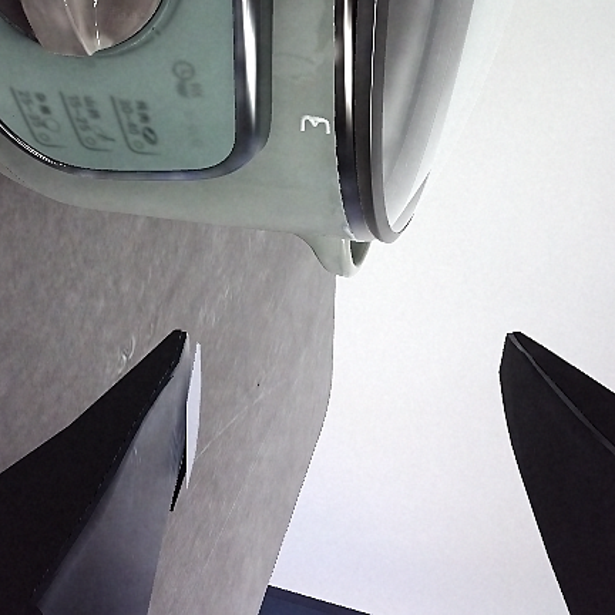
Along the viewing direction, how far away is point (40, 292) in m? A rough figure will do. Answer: 0.32 m
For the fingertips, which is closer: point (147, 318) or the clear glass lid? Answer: the clear glass lid
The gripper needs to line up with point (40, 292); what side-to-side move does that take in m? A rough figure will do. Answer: left by 0.11 m
